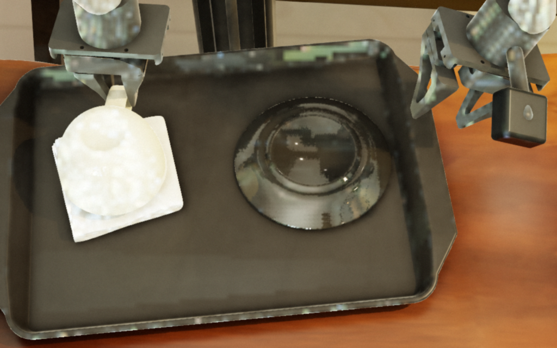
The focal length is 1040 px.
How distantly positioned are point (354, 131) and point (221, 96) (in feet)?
0.48

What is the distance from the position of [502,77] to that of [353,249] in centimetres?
21.4

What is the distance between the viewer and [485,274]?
3.191ft

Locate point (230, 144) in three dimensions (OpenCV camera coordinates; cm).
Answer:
(-4.8, -2.9, 104.7)

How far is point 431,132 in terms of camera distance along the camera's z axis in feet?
3.36

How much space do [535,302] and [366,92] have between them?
0.28 metres

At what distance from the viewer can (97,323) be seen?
37.33 inches

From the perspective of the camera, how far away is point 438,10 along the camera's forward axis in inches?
35.79

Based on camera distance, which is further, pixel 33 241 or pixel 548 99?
pixel 548 99

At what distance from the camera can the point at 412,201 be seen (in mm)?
998

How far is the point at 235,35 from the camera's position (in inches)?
53.18

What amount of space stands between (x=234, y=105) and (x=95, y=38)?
0.19 m

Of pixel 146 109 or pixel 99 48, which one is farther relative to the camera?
pixel 146 109

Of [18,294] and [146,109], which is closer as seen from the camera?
[18,294]

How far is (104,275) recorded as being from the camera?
0.97 meters

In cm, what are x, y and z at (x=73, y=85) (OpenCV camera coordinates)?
(-21.3, -9.3, 108.8)

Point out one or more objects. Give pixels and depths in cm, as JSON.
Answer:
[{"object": "black saucer", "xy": [311, 179], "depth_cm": 99.9}, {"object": "white cup", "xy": [123, 178], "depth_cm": 94.8}]

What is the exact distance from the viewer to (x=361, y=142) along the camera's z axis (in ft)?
3.36
